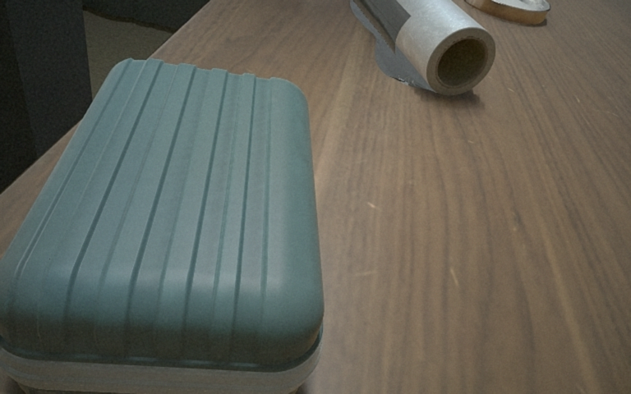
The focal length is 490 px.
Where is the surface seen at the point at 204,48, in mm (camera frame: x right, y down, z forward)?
(-68, -90, 297)

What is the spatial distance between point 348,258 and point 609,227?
0.139m

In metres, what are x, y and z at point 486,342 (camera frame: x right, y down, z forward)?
(0.059, 0.051, 0.170)

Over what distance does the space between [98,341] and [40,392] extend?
0.100 feet

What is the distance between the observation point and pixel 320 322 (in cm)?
11.4

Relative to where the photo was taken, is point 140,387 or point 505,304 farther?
point 505,304

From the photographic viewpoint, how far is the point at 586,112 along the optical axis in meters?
0.337

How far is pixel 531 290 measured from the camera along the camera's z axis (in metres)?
0.194

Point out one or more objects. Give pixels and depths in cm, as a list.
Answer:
- plastic wrap roll [410, 42]: 31.4 cm

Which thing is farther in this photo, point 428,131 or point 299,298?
point 428,131

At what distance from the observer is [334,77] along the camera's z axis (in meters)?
0.302

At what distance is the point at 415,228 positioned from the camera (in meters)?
0.208

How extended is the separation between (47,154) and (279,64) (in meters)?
0.149

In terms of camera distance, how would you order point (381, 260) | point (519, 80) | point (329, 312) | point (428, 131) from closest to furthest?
point (329, 312) → point (381, 260) → point (428, 131) → point (519, 80)

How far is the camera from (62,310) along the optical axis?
3.90 inches

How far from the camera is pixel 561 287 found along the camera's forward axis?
0.198m

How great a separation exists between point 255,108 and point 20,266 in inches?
3.47

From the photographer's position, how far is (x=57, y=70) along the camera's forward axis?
61.0 centimetres
